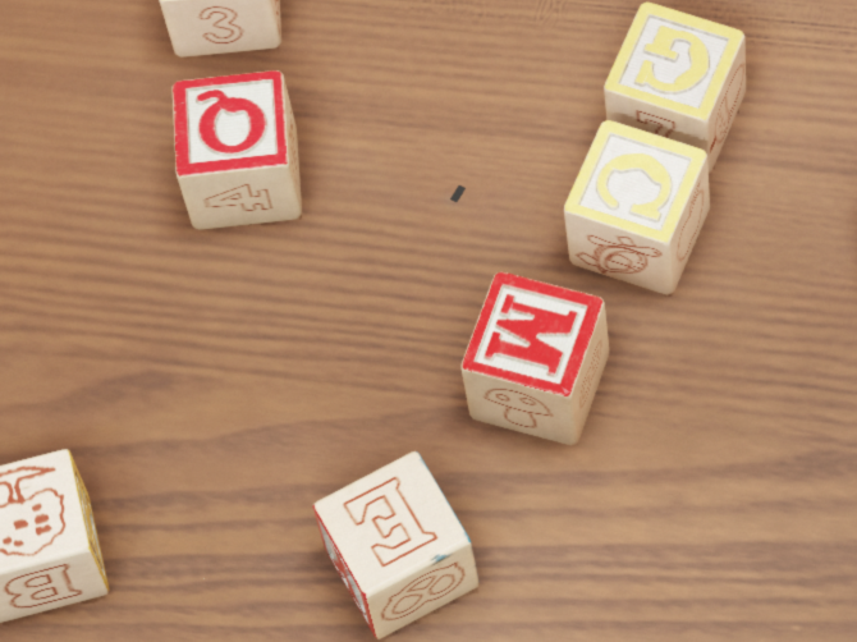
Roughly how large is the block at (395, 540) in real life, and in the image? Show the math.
True span ≈ 4.0 cm
Edges: (362, 478), (433, 611)
Span in pixels = √((433 - 362)² + (611 - 478)²) = 151 px
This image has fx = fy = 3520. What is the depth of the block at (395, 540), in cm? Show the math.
Depth = focal length · true span / span in pixels = 3520 · 4.0 / 151 = 93.2 cm
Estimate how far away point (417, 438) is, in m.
0.92
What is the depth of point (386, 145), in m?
0.96
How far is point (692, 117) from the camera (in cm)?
93.1
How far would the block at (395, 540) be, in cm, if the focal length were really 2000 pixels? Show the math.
Depth = focal length · true span / span in pixels = 2000 · 4.0 / 151 = 53.0 cm
